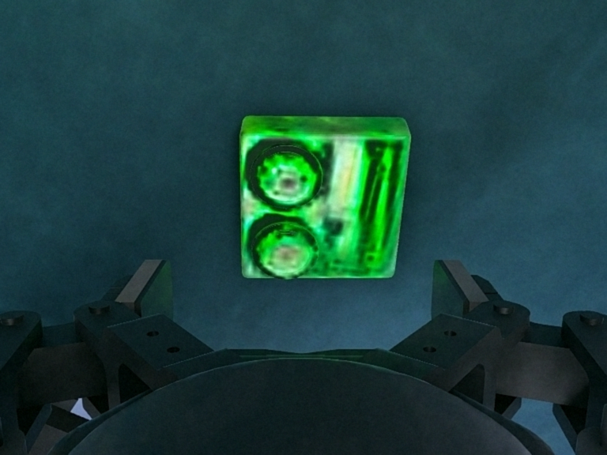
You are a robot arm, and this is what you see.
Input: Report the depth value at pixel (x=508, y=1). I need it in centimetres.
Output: The depth is 23.1 centimetres.
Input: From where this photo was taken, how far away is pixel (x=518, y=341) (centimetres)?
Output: About 14.9 centimetres.
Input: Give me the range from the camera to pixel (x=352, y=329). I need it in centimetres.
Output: 30.9 centimetres.
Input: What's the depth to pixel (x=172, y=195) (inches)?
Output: Looks like 10.7 inches.
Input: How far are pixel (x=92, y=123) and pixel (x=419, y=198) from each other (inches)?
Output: roughly 5.3 inches
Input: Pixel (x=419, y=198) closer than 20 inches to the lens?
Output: yes
